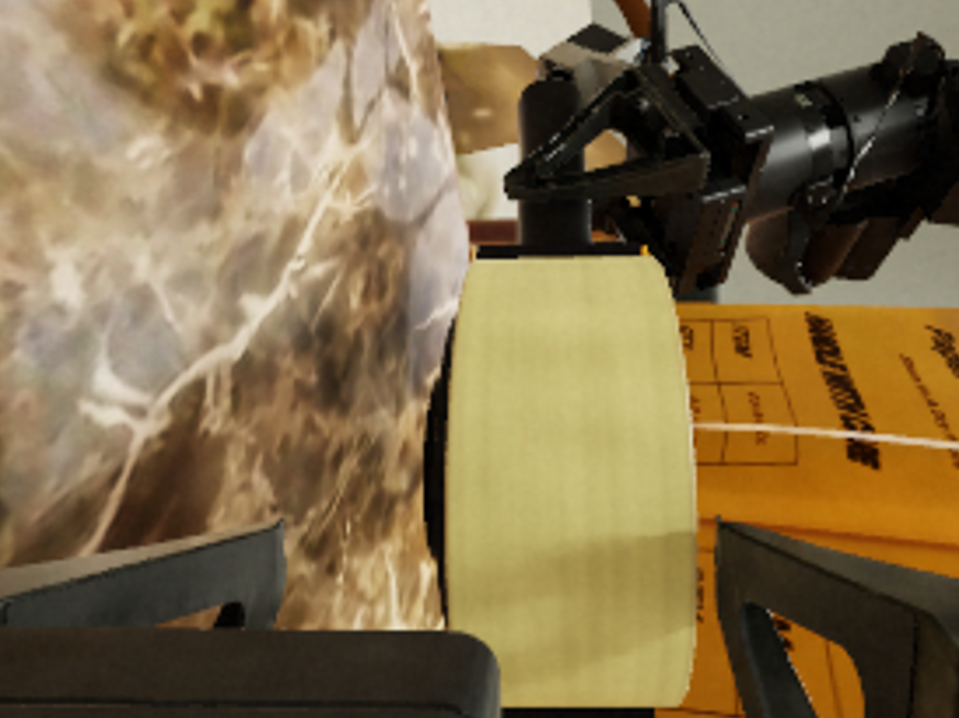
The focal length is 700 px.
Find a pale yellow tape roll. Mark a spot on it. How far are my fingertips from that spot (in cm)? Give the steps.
Where the fingertips would meet: pixel (497, 556), depth ≈ 13.6 cm
Pale yellow tape roll: pixel (565, 478), depth ≈ 13.4 cm
Forward = object depth − fingertip depth = 13.4 − 13.6 = -0.2 cm
Right of the fingertips ≈ 1.3 cm
Down from the fingertips ≈ -1.6 cm
Total distance = √(forward² + right² + down²) = √((-0.2)² + 1.3² + (-1.6)²) = 2.1 cm
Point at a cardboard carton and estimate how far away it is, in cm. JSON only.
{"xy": [838, 443], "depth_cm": 96.9}
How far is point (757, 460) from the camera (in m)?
0.970
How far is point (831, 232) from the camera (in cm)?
36.6
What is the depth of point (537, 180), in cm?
28.3
